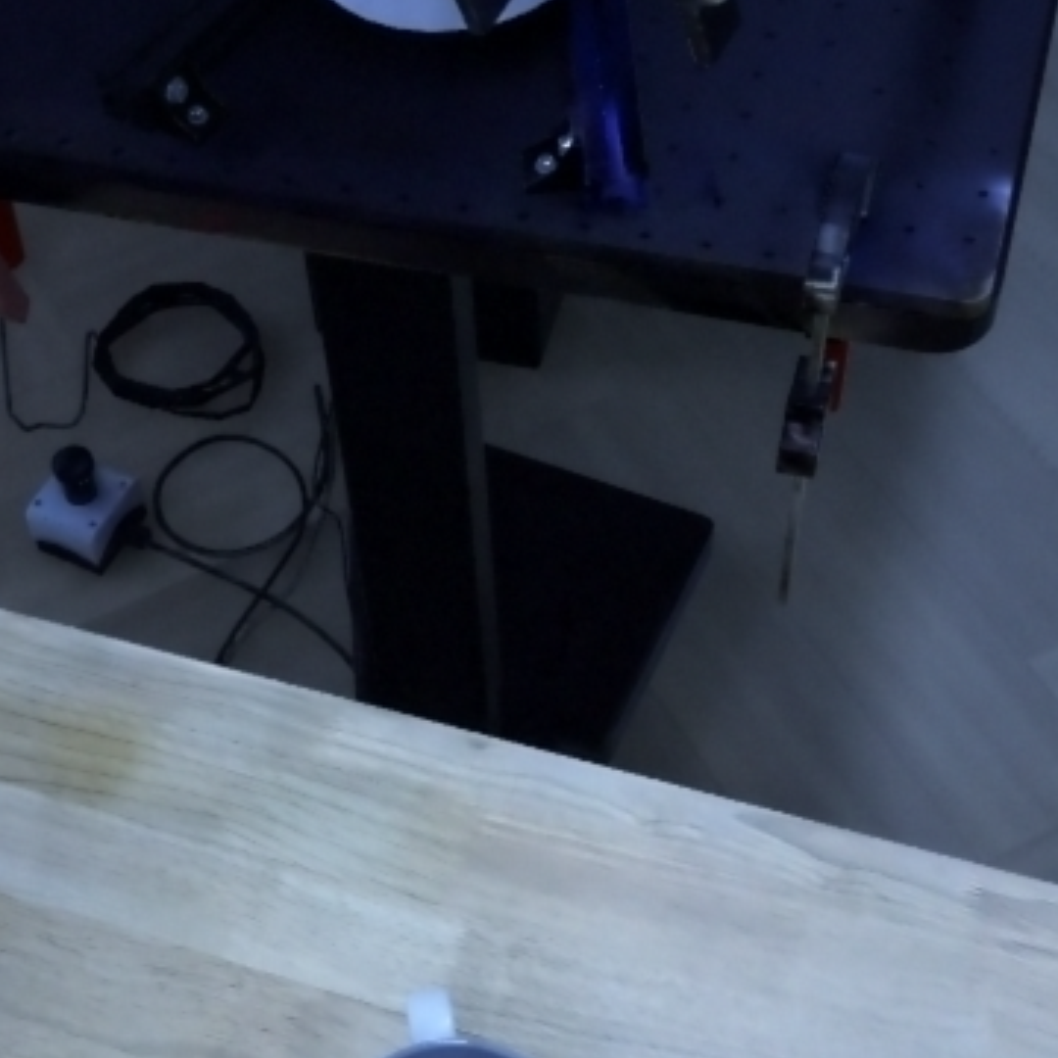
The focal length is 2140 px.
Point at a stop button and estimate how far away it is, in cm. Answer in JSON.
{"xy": [92, 495], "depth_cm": 186.4}
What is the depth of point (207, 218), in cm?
108.5
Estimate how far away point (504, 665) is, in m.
1.753
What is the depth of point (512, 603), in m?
1.788
